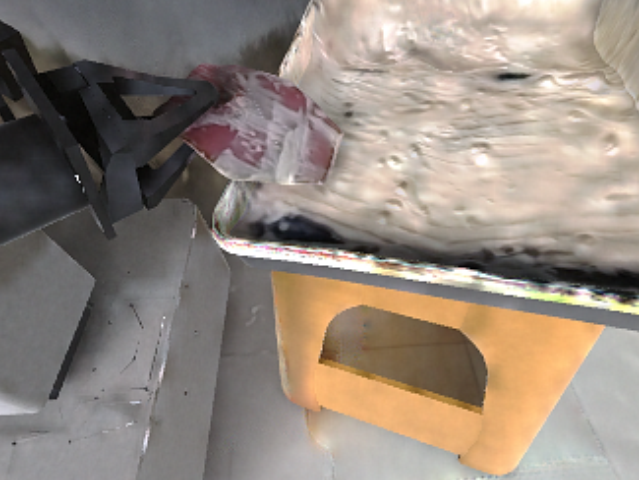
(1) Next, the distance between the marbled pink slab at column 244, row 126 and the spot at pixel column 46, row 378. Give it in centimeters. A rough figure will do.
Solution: 37 cm
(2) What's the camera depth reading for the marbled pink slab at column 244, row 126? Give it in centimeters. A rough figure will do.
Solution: 25 cm
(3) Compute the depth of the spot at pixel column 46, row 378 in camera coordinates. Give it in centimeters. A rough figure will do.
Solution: 40 cm
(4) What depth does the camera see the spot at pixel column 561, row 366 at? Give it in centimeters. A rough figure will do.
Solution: 33 cm
